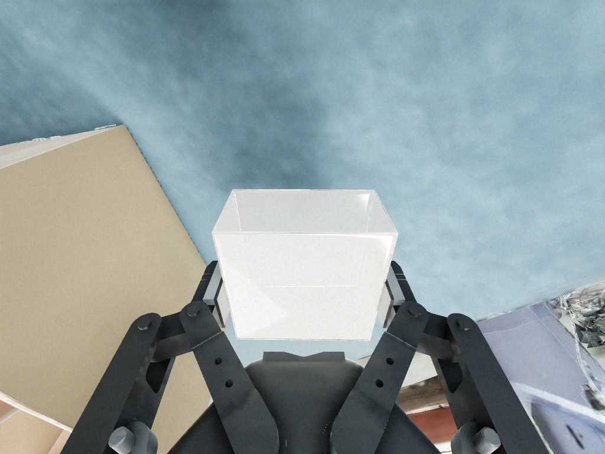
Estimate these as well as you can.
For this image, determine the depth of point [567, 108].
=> Approximately 0.180 m.
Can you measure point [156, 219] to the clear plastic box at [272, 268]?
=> Approximately 0.135 m.
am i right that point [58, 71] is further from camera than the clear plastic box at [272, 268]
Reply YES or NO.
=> YES.
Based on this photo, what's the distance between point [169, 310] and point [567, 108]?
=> Approximately 0.329 m.
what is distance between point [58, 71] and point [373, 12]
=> Approximately 0.208 m.
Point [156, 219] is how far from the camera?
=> Approximately 0.206 m.
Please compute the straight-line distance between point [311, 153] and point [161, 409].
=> Approximately 0.211 m.
